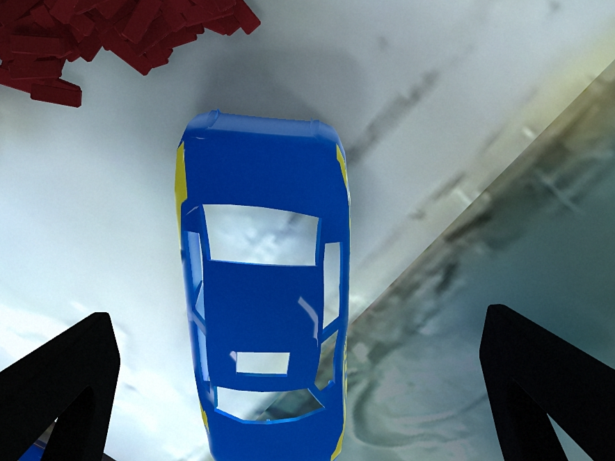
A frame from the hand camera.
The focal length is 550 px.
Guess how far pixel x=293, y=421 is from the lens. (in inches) In this image, the depth of pixel x=293, y=421 is roughly 7.0 inches.
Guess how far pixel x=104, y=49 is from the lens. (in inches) In this image, the depth of pixel x=104, y=49 is roughly 6.0 inches.
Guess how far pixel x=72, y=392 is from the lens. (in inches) In this image, the depth of pixel x=72, y=392 is roughly 3.6 inches.
